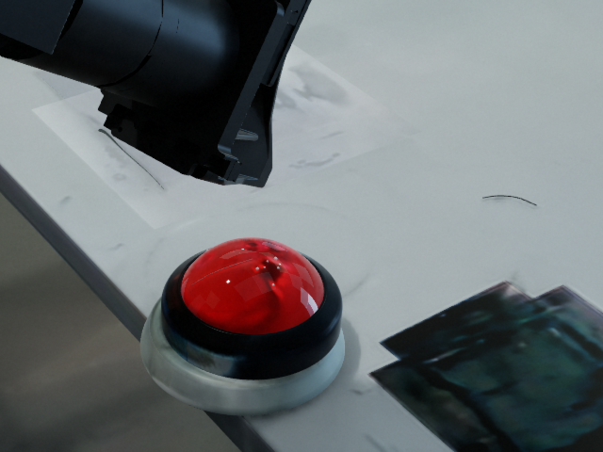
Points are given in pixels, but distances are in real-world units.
Operator: What is the distance between pixel (x=154, y=133) and pixel (x=232, y=249), measured point to point?
Robot: It comes to 6.1 inches.
Operator: Roughly how far is the red button near (x=241, y=337) from pixel (x=154, y=97) in the actual scene?
Robot: ~7.7 inches
Operator: Is the red button near (x=241, y=337) in excess of 10 inches from the lens? Yes or no?
Robot: Yes
Operator: Say how far pixel (x=215, y=404) is from pixel (x=179, y=433).
Robot: approx 40.9 inches
Operator: Depth of pixel (x=16, y=366) from the viewer?
Robot: Close to 71.6 inches.
